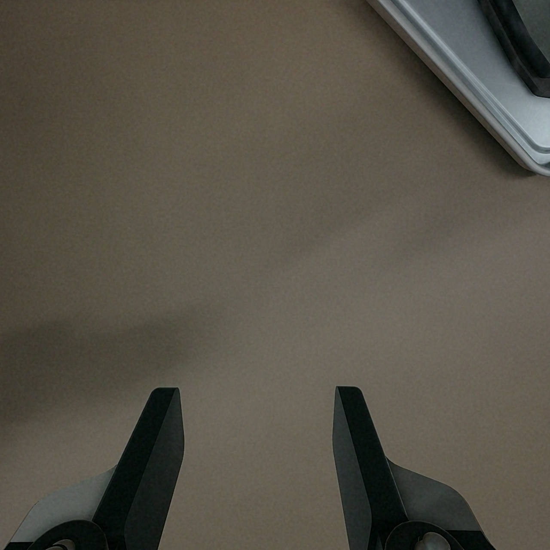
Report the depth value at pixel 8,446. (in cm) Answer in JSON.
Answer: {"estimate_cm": 18}
